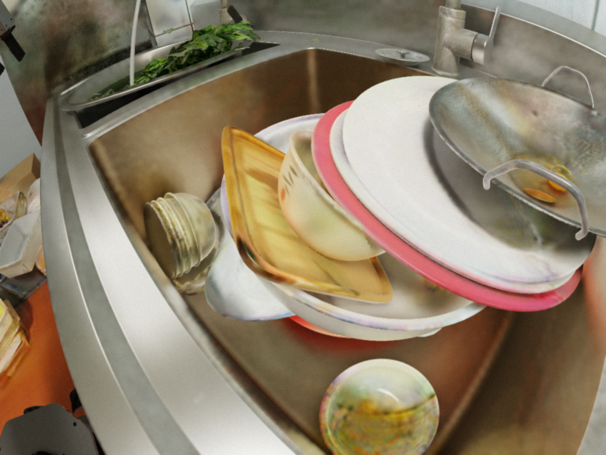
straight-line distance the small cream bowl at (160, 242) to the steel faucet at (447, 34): 53 cm
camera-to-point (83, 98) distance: 50 cm
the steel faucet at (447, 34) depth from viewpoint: 30 cm
